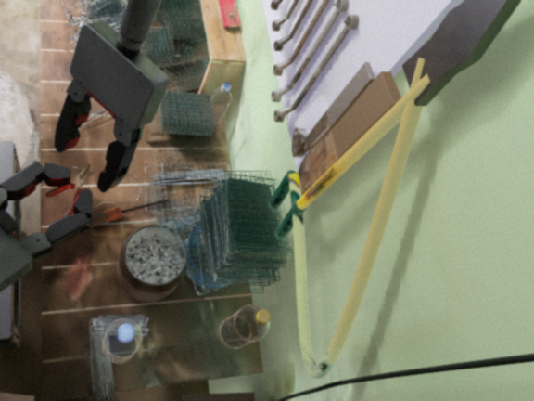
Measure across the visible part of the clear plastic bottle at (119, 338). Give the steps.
Real size ≈ 6.6 cm
Endpoints: (106, 329), (136, 351)
Size in the image = sqrt((136 - 106)^2 + (351 - 329)^2) = 37 px
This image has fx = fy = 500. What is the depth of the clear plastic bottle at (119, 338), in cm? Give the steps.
Depth = focal length * real size / size in the image = 500 * 6.6 / 37 = 89.2 cm
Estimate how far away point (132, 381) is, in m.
1.005
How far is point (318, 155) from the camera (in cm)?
75.8
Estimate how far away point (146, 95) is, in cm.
85.0
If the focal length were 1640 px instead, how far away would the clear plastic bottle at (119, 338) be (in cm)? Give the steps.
Depth = focal length * real size / size in the image = 1640 * 6.6 / 37 = 292.5 cm
